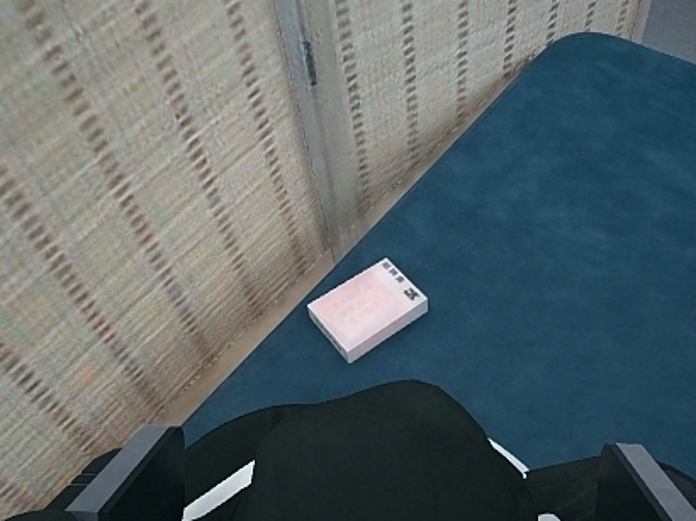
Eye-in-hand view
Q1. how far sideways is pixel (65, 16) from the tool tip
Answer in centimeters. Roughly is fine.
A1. 20 cm to the left

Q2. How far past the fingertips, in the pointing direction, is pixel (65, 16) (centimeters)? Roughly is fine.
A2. 30 cm

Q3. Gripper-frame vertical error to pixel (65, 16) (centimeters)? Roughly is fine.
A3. 15 cm up

